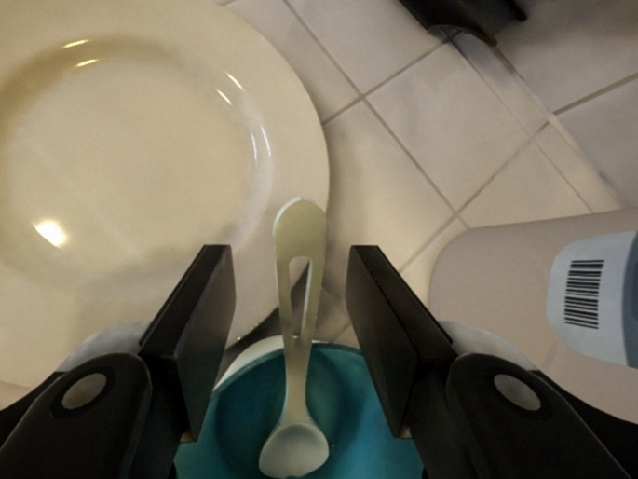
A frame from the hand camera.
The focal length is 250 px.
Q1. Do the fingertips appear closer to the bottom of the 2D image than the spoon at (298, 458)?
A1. No.

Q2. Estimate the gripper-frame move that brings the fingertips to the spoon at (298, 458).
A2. The gripper should go 0.005m right, 0.116m down and 0.009m forward.

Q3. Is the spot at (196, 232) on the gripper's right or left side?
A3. Confirmed: left.

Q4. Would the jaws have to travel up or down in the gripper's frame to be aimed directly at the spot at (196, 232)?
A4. To aim directly at the spot at (196, 232), the end effector must shift, in its own frame, down.

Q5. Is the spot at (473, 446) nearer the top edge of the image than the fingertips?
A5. No.

